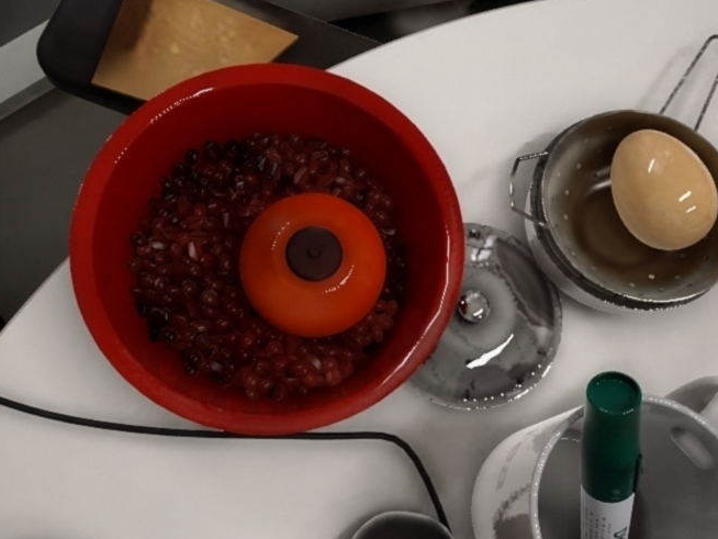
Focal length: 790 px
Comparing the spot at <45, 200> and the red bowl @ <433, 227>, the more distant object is the spot at <45, 200>.
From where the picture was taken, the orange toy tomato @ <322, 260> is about 33 centimeters away.
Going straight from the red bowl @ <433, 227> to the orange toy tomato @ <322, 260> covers 6 centimeters.
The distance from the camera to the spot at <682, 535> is 32 centimeters.
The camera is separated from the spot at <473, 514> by 35 centimeters.
